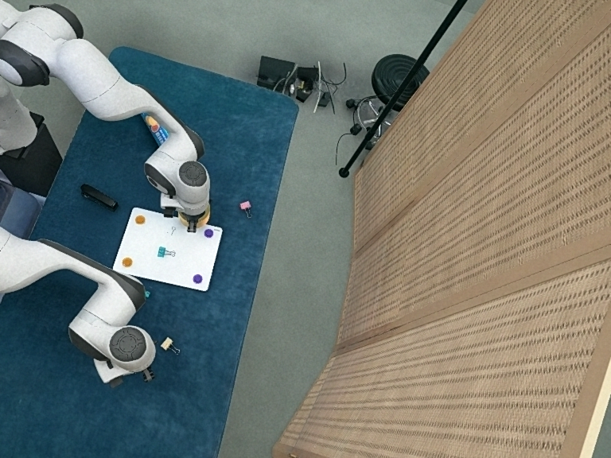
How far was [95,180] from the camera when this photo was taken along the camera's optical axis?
1547 millimetres

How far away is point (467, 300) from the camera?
47.48 inches

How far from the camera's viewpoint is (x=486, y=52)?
144.3 cm

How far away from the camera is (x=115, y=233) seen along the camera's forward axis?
1.504 metres

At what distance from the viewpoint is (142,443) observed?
132.2cm

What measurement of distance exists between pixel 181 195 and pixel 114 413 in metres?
0.651

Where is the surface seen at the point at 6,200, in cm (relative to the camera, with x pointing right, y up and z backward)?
(-101.2, 9.6, -160.2)

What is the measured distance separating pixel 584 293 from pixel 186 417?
1.090 metres

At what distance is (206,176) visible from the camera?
1.209 metres

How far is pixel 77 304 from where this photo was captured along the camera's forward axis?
1.407 metres

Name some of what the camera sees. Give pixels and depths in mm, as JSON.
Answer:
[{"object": "black case", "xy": [267, 71], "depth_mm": 2723}, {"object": "whiteboard", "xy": [138, 249], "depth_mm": 1498}, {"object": "black stapler", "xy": [99, 196], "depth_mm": 1483}]

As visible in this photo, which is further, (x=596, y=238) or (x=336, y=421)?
(x=336, y=421)

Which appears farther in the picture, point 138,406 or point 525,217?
point 138,406

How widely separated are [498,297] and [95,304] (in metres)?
0.874

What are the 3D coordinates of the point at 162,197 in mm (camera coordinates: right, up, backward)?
(-396, 87, -1312)

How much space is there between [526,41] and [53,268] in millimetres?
1258

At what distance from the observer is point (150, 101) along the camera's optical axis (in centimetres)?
115.7

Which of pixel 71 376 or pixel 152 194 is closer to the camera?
pixel 71 376
